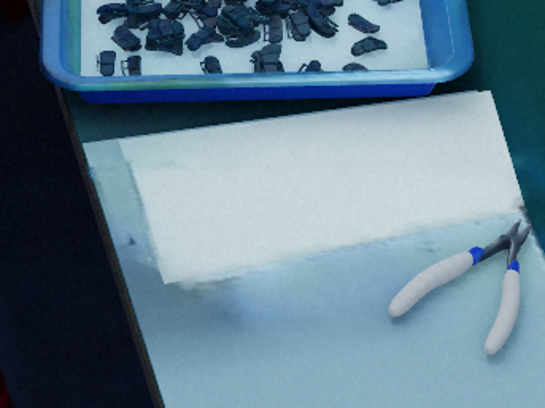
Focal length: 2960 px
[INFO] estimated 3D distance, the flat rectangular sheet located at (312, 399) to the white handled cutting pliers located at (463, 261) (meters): 0.17
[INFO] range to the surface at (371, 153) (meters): 2.23
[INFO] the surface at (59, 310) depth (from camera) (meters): 3.13
